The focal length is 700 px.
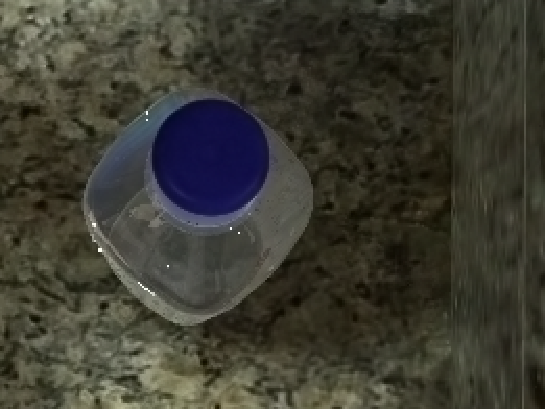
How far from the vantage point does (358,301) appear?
35.4 centimetres

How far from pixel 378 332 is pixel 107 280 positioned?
5.36 inches

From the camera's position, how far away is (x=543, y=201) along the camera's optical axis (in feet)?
0.879

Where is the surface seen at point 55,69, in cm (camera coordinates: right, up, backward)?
(-11.0, 6.8, -35.2)

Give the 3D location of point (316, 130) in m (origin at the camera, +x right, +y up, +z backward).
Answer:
(0.020, 0.036, -0.367)

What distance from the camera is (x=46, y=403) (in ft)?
1.046

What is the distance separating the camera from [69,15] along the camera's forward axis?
358 millimetres

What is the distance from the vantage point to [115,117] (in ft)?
1.155

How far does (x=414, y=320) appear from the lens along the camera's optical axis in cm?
35.6

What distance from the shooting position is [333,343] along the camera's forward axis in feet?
1.140

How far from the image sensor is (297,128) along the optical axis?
366 millimetres

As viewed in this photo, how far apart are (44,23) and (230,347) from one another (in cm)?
18.8

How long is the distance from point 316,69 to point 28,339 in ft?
0.649

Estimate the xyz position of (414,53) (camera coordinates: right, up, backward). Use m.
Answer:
(0.069, 0.075, -0.383)

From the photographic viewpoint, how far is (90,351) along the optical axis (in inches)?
12.88

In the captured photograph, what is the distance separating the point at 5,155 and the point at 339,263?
0.175 metres
